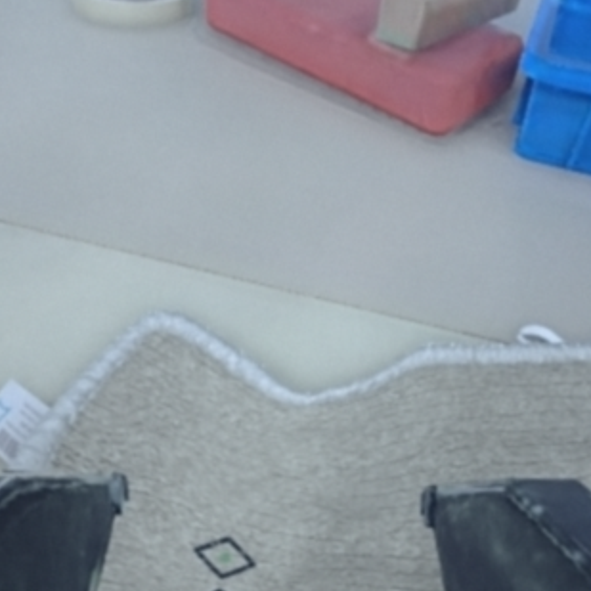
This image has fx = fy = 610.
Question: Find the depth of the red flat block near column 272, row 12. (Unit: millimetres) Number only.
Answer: 468

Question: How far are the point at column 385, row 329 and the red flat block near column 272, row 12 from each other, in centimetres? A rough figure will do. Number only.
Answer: 31

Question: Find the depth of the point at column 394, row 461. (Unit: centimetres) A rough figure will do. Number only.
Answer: 20

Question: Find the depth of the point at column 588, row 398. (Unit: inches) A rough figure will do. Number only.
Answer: 9

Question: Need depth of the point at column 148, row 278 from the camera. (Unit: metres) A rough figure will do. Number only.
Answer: 0.28

